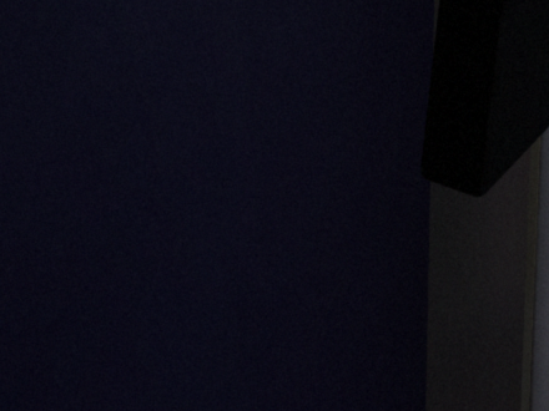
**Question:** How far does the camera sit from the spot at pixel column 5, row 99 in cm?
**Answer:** about 83.6 cm

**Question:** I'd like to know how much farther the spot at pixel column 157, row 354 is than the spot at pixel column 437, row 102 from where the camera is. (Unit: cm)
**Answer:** about 39.1 cm

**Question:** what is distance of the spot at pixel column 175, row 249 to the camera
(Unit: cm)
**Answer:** about 91.9 cm

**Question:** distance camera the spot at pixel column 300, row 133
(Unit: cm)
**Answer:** about 96.5 cm

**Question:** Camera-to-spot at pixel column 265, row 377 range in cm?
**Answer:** about 97.6 cm

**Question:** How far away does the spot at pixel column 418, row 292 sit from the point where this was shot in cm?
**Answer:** about 104.7 cm

